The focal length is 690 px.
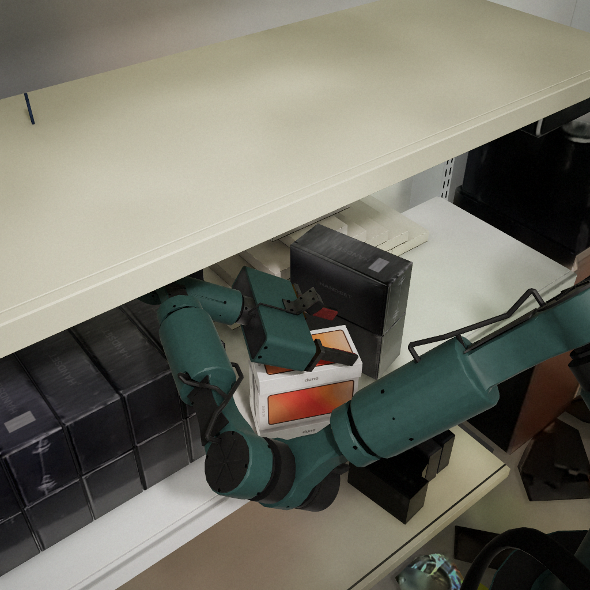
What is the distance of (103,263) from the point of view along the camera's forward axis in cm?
64.0

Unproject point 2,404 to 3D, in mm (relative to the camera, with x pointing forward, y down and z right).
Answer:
(820, 131, -348)

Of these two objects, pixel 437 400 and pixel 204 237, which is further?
pixel 204 237

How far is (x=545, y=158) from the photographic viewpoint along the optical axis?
1.567m

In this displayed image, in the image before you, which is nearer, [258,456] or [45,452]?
[258,456]

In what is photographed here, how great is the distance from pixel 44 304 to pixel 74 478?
0.342 meters

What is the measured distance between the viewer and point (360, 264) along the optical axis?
1034mm

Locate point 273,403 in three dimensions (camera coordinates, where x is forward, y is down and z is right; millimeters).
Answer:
(973, 154, -31)

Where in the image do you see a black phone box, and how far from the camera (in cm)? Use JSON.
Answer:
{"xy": [356, 271], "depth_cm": 102.0}

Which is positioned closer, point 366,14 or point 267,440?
point 267,440

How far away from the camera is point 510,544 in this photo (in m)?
1.071

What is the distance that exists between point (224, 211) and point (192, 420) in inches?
13.98

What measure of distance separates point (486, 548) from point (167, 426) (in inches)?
22.69

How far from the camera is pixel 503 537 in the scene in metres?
1.094

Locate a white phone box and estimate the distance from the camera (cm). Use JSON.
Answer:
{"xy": [262, 392], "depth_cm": 94.4}

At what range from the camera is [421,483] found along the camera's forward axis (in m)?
1.574

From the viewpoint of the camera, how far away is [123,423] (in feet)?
2.811

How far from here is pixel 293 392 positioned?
0.968 m

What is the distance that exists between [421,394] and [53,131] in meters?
0.563
